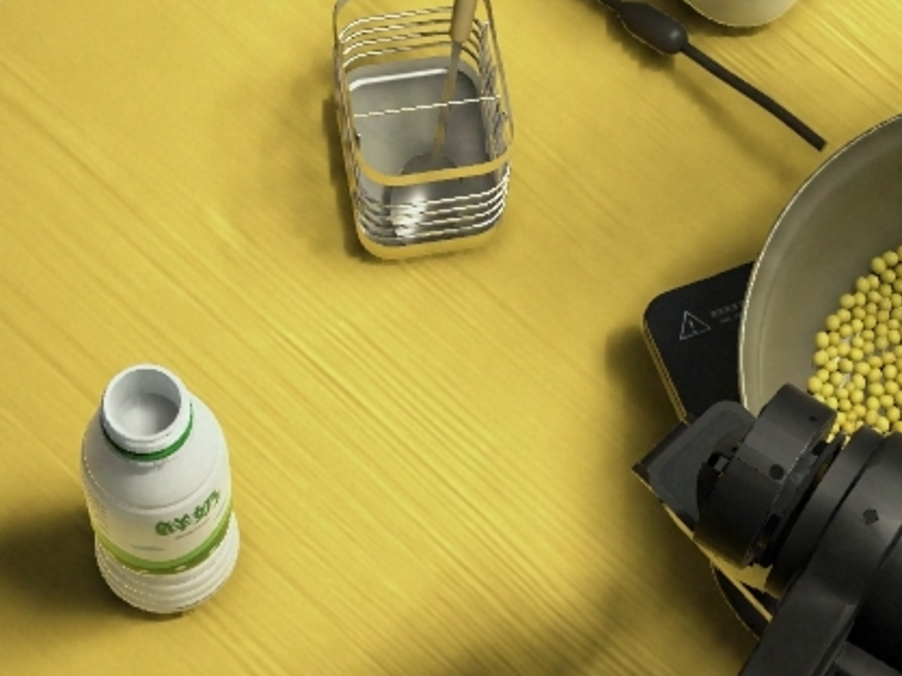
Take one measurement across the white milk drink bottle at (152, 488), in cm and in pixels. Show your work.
True size ≈ 6.0 cm
Edges: (86, 498), (230, 478)
Size in pixels = √((230 − 86)² + (498 − 478)²) = 145 px
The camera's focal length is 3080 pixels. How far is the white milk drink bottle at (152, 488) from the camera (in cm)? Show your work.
Distance from the camera = focal length × true size ÷ size in pixels = 3080 × 6.0 ÷ 145 = 127.4 cm
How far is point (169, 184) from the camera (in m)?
1.471
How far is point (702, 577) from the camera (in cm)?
141.5
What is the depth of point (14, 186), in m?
1.463
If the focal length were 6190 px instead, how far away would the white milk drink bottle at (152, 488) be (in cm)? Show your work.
Distance from the camera = focal length × true size ÷ size in pixels = 6190 × 6.0 ÷ 145 = 256.1 cm
